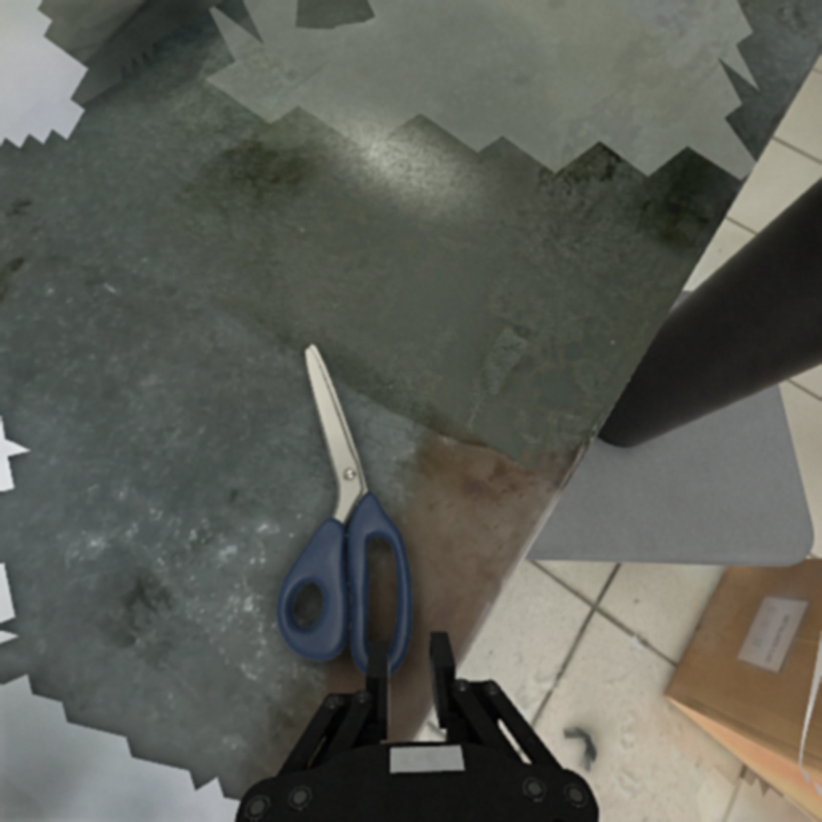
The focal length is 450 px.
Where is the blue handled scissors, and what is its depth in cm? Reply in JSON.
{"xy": [323, 565], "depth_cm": 22.1}
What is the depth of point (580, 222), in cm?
30.7
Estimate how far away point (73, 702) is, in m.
0.21
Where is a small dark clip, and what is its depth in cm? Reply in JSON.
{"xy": [593, 750], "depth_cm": 78.5}
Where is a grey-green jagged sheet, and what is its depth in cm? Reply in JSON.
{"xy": [615, 90], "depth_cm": 34.2}
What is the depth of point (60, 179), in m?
0.30
